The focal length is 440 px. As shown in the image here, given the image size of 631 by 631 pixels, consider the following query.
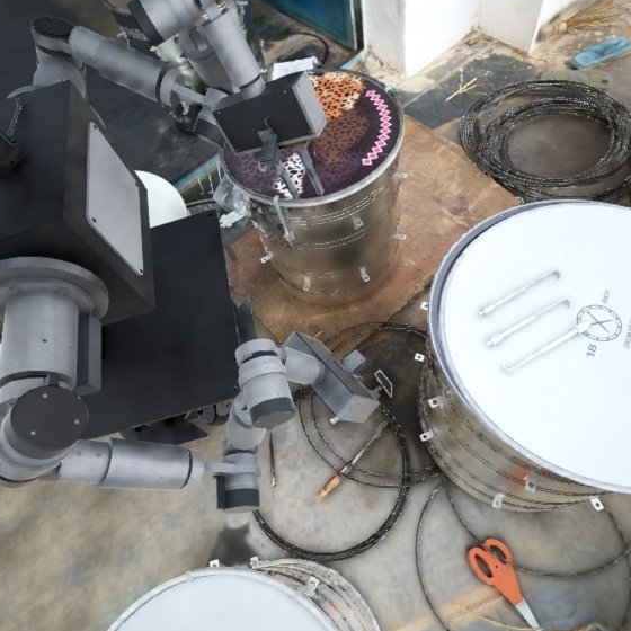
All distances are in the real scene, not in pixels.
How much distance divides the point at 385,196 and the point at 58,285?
70.1 cm

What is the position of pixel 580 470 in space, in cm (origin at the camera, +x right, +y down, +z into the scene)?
(34.5, 20.1, 55.8)

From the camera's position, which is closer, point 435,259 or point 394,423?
point 394,423

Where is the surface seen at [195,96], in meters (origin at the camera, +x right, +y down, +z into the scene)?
(-0.218, -0.400, 0.826)

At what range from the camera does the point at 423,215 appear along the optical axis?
1384mm

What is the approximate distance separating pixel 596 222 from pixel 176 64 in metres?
1.384

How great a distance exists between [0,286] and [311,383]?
0.420m

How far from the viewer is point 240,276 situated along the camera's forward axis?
1.403 metres

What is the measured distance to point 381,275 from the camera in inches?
49.26

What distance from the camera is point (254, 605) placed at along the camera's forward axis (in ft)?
1.925

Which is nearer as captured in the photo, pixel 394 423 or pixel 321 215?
pixel 321 215

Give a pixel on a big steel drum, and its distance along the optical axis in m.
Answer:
(485, 471), 0.779 m

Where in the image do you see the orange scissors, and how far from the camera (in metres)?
[505, 574], 0.914 metres

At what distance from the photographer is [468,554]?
3.111ft

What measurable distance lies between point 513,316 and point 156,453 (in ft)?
1.869

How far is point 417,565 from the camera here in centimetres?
95.4

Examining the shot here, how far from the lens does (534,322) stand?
0.666 meters

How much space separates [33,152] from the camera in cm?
61.6
